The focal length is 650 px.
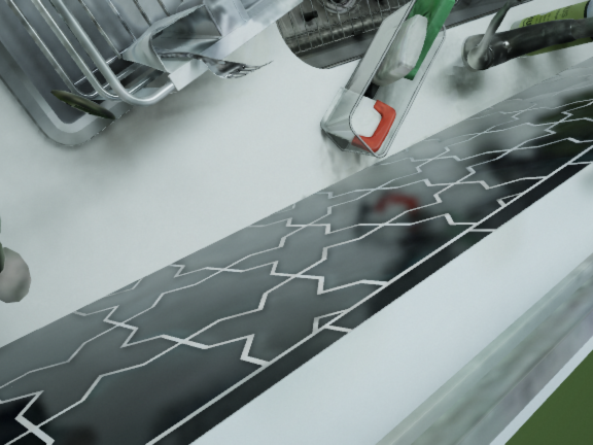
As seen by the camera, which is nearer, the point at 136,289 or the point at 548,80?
the point at 136,289

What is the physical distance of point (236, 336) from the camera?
1.409ft

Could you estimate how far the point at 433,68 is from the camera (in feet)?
3.110

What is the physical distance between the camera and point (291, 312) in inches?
17.31

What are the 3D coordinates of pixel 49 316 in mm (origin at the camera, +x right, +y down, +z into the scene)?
(-226, 87, 602)

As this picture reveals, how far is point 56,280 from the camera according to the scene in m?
0.606

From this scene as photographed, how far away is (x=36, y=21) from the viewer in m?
0.595

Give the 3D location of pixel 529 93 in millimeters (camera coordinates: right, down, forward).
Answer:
(374, -207, 1044)

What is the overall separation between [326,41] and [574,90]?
41.2cm

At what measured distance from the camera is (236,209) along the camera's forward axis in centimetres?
73.1

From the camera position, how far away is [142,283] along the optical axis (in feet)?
2.087

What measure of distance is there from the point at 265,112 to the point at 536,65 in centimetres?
59.6

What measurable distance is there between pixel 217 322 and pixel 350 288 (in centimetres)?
9.8

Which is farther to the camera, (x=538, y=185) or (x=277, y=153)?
(x=277, y=153)

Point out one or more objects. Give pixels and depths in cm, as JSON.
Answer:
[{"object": "metal dish rack", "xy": [118, 90], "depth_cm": 51.0}, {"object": "sink grid", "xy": [310, 14], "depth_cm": 109.1}, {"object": "clear sponge caddy", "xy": [372, 57], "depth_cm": 81.9}, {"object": "steel fork", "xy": [222, 71], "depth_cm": 53.0}, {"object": "tap lever", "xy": [479, 55], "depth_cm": 89.1}]

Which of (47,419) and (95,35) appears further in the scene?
(95,35)

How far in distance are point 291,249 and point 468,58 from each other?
474mm

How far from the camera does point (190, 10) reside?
550 mm
